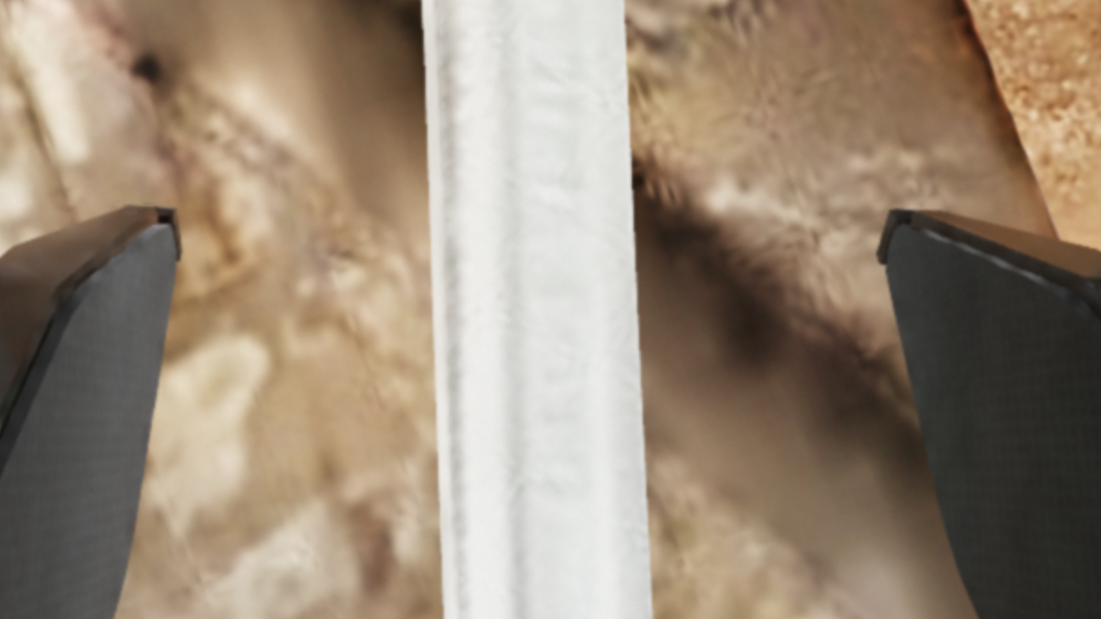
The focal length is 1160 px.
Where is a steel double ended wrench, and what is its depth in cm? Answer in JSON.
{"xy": [497, 72], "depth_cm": 12.2}
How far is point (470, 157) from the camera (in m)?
0.12
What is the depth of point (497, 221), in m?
0.12
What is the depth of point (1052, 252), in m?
0.09
